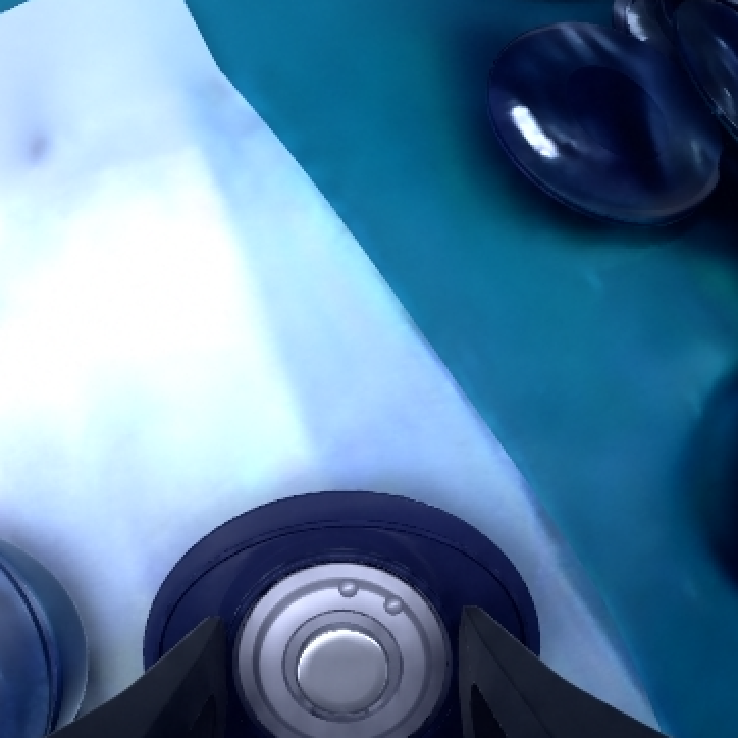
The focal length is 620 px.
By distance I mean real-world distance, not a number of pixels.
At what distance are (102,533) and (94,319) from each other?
2.05 inches

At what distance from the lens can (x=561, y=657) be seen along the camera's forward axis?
0.414 feet

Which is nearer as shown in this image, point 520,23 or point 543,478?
point 543,478

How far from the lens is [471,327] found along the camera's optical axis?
0.485 feet

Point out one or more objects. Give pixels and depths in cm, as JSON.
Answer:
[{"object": "speaker plate", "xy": [657, 141], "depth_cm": 15.0}]

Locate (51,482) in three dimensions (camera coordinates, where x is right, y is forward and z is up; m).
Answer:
(-0.075, 0.132, -0.027)

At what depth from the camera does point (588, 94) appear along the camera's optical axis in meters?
0.15

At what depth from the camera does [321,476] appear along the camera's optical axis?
0.444 feet

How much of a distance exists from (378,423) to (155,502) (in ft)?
0.18

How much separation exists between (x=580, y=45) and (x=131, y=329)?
146 mm

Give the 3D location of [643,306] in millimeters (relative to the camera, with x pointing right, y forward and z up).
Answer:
(72, 152, 16)

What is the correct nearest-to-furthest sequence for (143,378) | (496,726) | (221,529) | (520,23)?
1. (496,726)
2. (221,529)
3. (143,378)
4. (520,23)

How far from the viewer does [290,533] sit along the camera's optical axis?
0.12 metres

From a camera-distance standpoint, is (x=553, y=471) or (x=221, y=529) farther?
(x=553, y=471)

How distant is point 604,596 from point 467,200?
10.6cm

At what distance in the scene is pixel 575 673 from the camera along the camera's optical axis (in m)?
0.12

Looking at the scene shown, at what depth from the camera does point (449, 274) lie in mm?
151

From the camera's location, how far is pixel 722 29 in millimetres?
148
